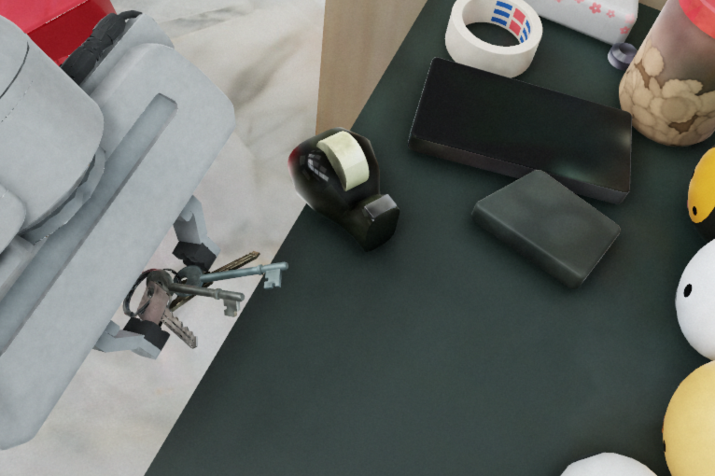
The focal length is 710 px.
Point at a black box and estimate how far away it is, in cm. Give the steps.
Location: (476, 127)
Edges: (419, 102), (630, 162)
Size in pixels = √((630 - 419)² + (162 - 102)²) = 219 px
Actual size ≈ 20.0 cm
Depth = focal length · actual size / size in pixels = 710 · 20.0 / 219 = 64.8 cm
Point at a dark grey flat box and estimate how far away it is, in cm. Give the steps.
Location: (537, 231)
Edges: (499, 189), (599, 260)
Size in pixels = √((599 - 499)² + (260 - 189)²) = 123 px
Actual size ≈ 10.0 cm
Depth = focal length · actual size / size in pixels = 710 · 10.0 / 123 = 57.7 cm
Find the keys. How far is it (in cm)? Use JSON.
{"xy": [156, 287], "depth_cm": 40.0}
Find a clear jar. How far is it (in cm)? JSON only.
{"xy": [710, 72], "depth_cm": 61.2}
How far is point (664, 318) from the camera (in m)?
0.58
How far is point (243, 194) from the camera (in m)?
1.23
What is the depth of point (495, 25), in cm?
75.5
